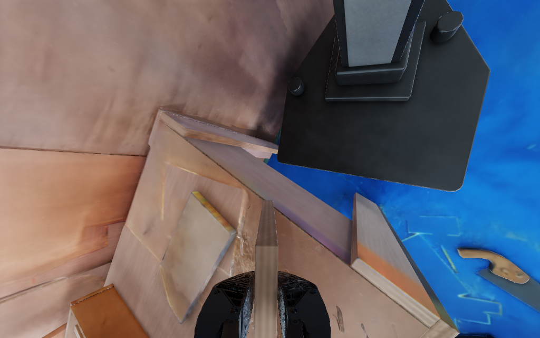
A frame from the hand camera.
Next: depth of the hand saw @ (501, 272) minus depth of point (17, 313).
Answer: 0.192 m.
Next: depth of point (539, 253) minus depth of point (198, 337).
Answer: 0.521 m.
Next: depth of point (215, 72) minus depth of point (99, 120).
Answer: 0.153 m.
